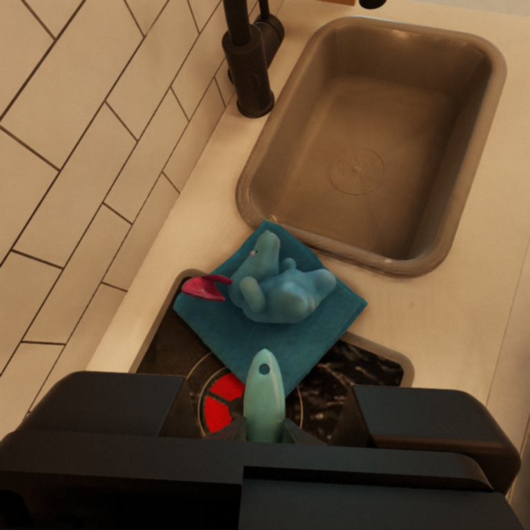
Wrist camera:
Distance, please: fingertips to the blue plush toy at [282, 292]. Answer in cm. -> around 7.3 cm
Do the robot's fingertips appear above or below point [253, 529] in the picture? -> above
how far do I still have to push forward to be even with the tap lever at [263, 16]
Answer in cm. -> around 21.9 cm
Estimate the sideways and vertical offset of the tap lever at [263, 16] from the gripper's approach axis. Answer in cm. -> 0.8 cm to the left, 21.1 cm up
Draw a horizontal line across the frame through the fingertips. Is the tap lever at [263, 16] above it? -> yes
